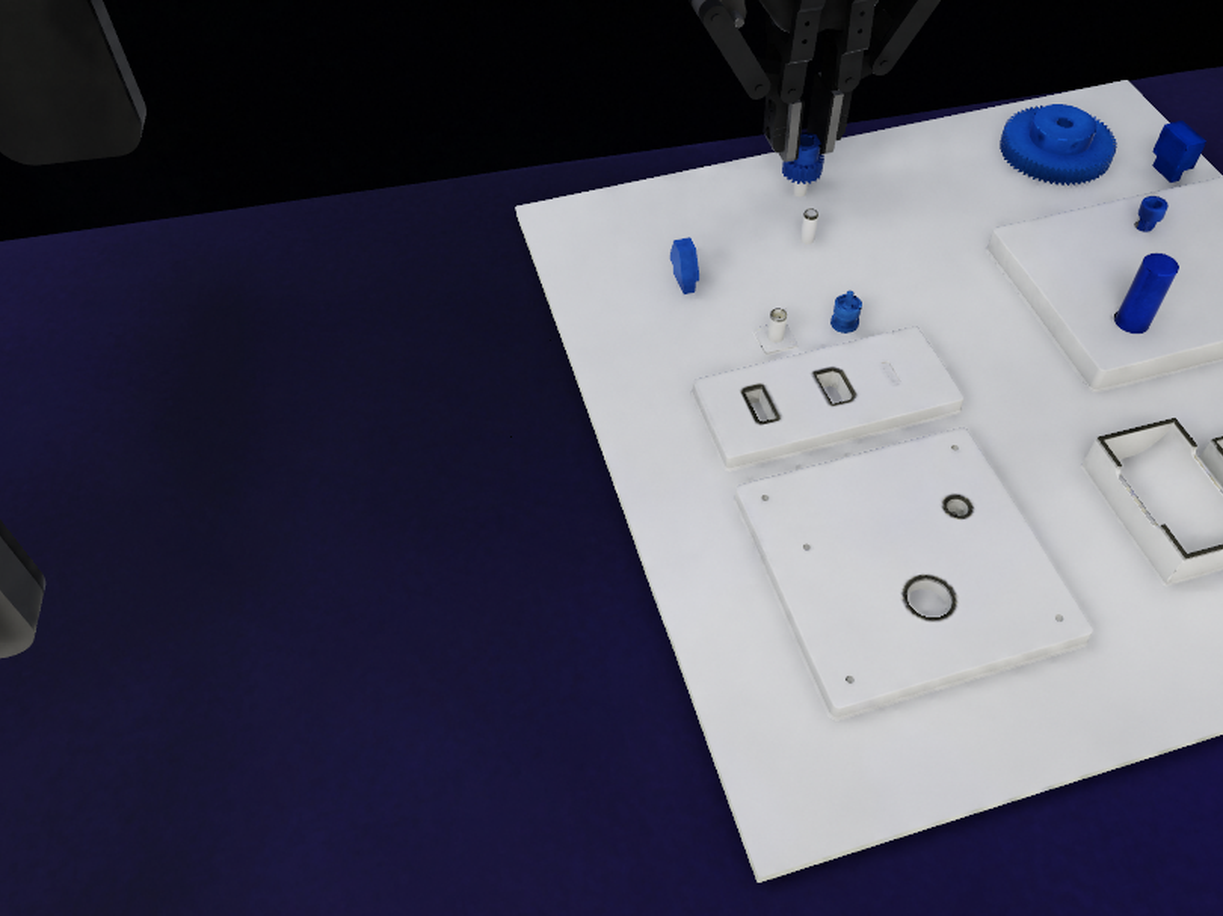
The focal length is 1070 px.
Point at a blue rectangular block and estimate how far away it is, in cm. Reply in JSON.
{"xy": [1175, 159], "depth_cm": 58.5}
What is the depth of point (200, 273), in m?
0.579
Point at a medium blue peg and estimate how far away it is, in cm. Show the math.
Pixel: (1146, 295)
Opposite edges: (1127, 331), (1165, 255)
Size in the image = √((1165 - 1127)² + (331 - 255)²) = 85 px
Real size ≈ 4.0 cm
Distance = focal length × real size / size in the image = 1070 × 4.0 / 85 = 50.4 cm
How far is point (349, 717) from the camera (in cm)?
42.3
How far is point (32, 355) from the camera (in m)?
0.545
